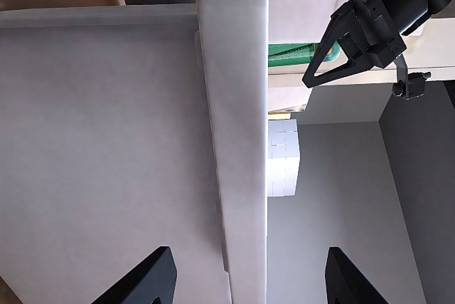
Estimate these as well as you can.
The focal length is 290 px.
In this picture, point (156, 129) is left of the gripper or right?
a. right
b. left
b.
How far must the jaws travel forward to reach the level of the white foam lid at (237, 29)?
2.0 centimeters.
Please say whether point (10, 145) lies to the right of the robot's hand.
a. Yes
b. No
b.
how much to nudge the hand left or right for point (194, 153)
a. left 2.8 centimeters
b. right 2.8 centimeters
a.
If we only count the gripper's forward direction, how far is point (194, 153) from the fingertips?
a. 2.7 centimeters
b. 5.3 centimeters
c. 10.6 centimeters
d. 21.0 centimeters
b.
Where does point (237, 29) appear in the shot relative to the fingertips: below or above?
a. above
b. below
a.
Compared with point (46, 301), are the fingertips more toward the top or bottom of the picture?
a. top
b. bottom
a.
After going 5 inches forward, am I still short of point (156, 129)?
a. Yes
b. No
b.
